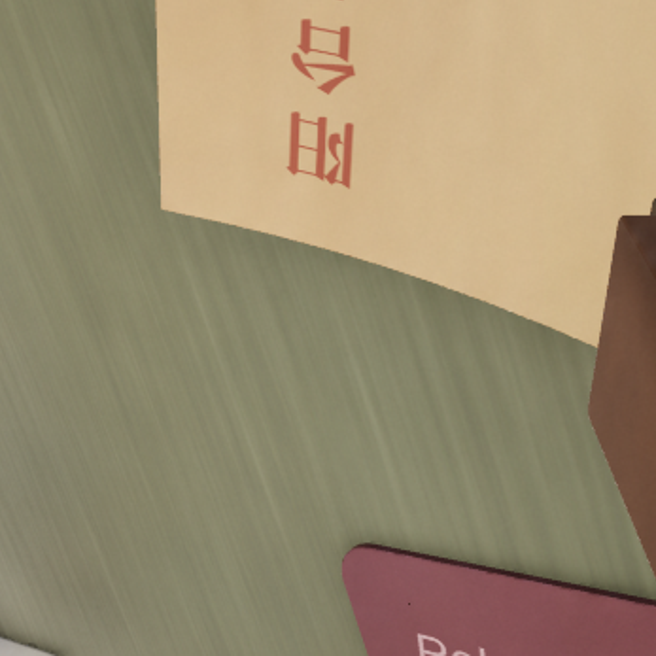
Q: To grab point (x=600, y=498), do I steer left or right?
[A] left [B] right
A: B
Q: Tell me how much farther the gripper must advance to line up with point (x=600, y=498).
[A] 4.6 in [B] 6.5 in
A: B
